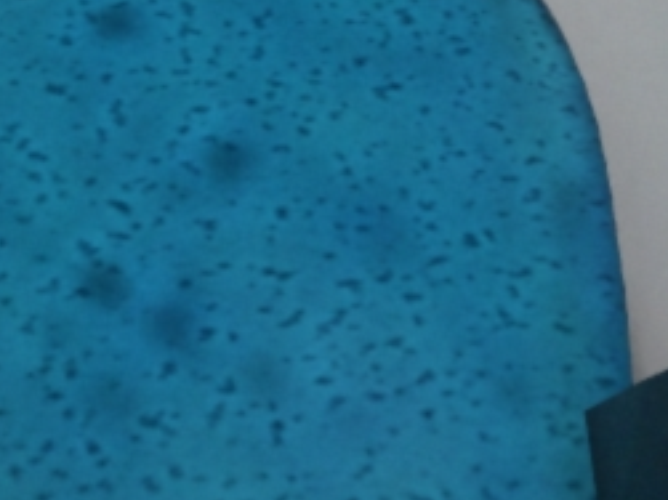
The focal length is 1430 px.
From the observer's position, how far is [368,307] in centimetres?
9.6

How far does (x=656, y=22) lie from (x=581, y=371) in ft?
0.264

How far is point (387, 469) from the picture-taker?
0.289ft

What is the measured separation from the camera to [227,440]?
8.8cm

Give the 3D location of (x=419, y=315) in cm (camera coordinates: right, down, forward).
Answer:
(0.6, 0.4, 9.6)

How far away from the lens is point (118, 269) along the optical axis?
96 mm

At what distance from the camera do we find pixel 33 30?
10.9 cm

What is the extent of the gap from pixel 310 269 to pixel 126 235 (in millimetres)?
13

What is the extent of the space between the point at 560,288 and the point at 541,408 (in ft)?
0.033

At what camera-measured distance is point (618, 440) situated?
0.083m

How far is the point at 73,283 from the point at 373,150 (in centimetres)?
2.5

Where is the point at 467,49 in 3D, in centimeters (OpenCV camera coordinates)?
(1.0, -1.6, 11.3)

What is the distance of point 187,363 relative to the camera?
9.1cm

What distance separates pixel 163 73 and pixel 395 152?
0.019 metres

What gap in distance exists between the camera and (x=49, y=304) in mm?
93

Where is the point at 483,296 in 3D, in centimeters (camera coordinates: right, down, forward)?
(1.0, 0.3, 9.7)

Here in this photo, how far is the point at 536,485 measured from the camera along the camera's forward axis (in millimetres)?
89

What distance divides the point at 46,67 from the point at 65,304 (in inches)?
0.86
